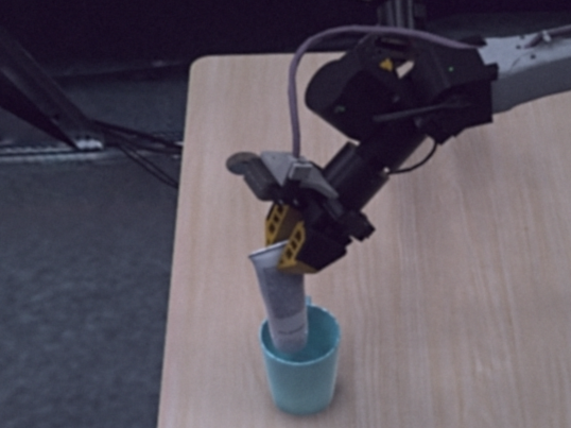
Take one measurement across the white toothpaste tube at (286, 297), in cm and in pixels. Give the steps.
Real size ≈ 4.5 cm
Opposite edges: (264, 304), (305, 292)
Apparent size = sqrt((305 - 264)^2 + (304 - 292)^2) = 43 px
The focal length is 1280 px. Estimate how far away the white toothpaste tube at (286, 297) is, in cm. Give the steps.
Depth = focal length * real size / apparent size = 1280 * 4.5 / 43 = 134.0 cm
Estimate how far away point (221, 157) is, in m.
1.766
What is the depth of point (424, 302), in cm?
156.4
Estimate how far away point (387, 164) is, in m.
1.252
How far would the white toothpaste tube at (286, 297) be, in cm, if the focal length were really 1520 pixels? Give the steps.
Depth = focal length * real size / apparent size = 1520 * 4.5 / 43 = 159.1 cm
